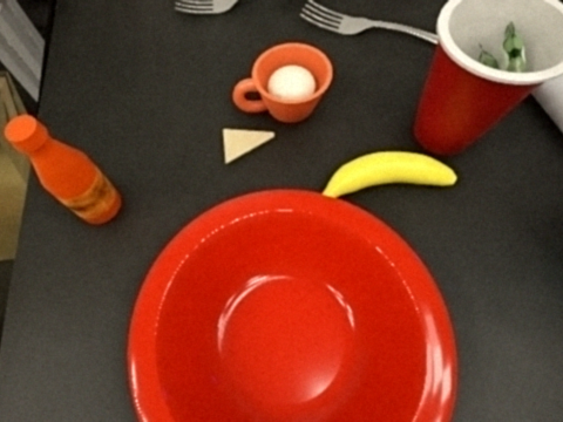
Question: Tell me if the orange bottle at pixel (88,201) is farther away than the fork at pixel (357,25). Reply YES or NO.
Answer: NO

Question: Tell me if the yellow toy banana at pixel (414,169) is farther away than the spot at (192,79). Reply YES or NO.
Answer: NO

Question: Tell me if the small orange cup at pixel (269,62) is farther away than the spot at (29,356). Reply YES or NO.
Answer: YES

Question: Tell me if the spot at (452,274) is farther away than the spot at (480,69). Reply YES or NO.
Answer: YES

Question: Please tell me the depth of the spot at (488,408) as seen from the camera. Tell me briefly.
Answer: 23.3cm from the camera.

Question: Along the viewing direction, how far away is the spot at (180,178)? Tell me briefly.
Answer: 29.8cm or so.

